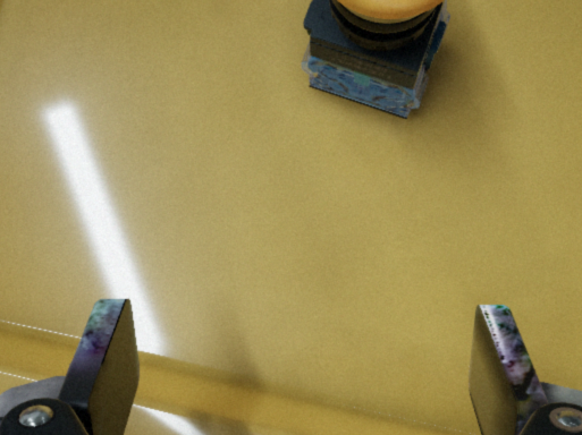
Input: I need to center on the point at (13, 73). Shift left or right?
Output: left
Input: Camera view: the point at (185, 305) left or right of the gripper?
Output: left
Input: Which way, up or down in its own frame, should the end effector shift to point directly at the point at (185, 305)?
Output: down
